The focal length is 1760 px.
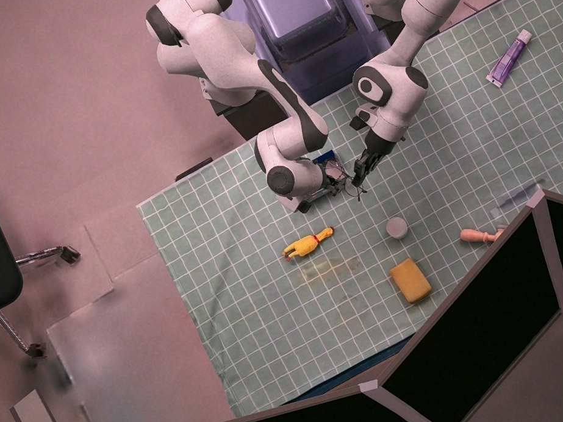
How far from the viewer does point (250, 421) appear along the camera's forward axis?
12.010 feet

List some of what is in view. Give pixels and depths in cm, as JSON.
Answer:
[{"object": "t-shaped toy", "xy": [469, 233], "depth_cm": 463.5}, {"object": "yellow rubber chicken", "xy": [306, 247], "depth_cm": 471.6}, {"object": "yellow sponge", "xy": [410, 282], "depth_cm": 463.8}, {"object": "wire rimmed eyeglasses", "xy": [332, 165], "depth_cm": 449.7}]

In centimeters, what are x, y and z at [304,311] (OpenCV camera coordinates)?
(6.0, 27.0, 471.3)

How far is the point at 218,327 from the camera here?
15.584 ft

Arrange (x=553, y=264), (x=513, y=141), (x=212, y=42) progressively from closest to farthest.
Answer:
(x=212, y=42) < (x=553, y=264) < (x=513, y=141)

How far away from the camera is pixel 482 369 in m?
4.76

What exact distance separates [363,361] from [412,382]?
71.5 centimetres

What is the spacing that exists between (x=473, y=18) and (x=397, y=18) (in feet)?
0.68

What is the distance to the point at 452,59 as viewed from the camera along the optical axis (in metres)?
4.77

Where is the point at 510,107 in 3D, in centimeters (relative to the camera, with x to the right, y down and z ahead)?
(61.3, -27.6, 471.3)

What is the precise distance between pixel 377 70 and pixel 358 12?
37.06 inches

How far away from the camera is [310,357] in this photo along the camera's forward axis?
4.68 meters

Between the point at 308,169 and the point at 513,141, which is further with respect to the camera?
the point at 513,141

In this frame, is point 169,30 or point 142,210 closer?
point 169,30

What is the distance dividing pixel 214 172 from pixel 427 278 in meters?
0.66

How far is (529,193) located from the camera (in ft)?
15.29

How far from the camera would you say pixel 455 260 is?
4.66 meters

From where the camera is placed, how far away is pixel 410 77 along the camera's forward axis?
4271mm
